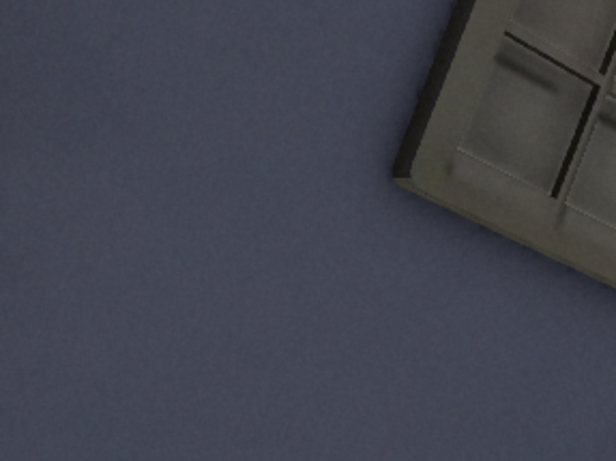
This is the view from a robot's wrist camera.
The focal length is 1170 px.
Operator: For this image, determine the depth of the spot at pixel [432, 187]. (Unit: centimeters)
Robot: It's roughly 23.1 centimeters from the lens.
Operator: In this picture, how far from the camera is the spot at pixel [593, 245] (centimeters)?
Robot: Close to 24.8 centimeters.
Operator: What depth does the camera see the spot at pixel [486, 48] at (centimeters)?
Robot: Around 23.3 centimeters.
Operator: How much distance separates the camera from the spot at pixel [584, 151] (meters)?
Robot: 0.245 meters.
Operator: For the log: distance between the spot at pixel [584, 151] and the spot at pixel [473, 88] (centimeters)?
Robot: I get 3.1 centimeters.
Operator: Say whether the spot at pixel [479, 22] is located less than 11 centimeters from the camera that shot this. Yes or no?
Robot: no
